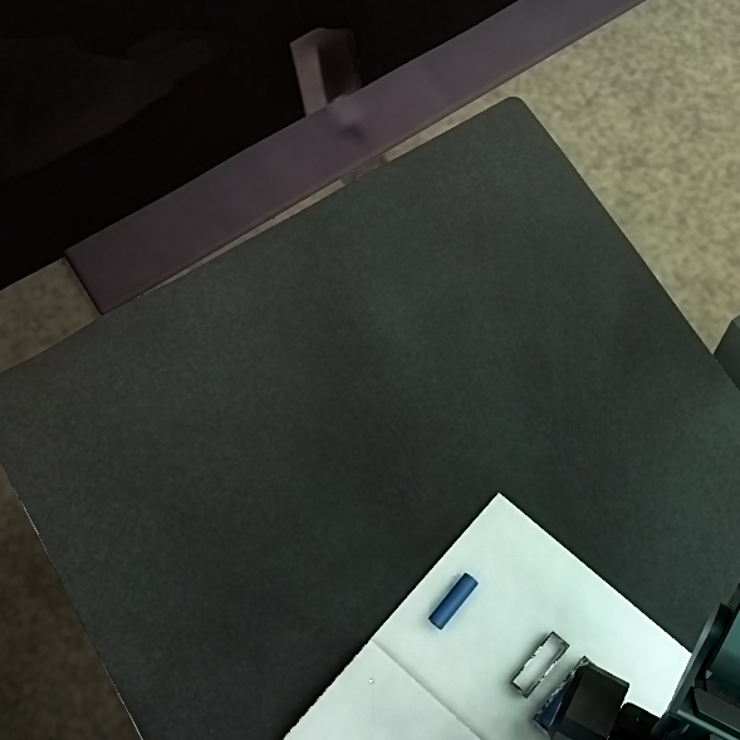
Comparing the spot at pixel column 642, row 434 and the spot at pixel column 13, row 354, the more distant object is the spot at pixel column 13, row 354.
Measured from the camera, the spot at pixel column 684, row 305 is two hundred six centimetres away.
The spot at pixel column 599, row 206 is at a depth of one hundred eighteen centimetres.
The range from the camera to the spot at pixel column 533, row 202 is one hundred eighteen centimetres.
In the comparison between the spot at pixel column 681, row 327 and the spot at pixel column 430, row 109, the closer to the camera is the spot at pixel column 681, row 327.
Measured point to point, the spot at pixel column 533, row 202 and the spot at pixel column 430, row 109 are one hundred six centimetres apart.
